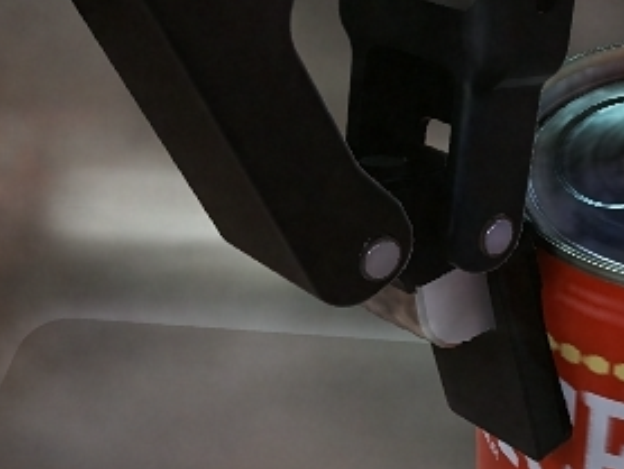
Point 225,414 and point 234,185: which of them is farther from the lens?
Point 225,414

From this vantage point, how far off is point 595,265 in cm?
17.4cm

I want to know how far point 371,373 is from the camera. Answer in cm.
31.5cm

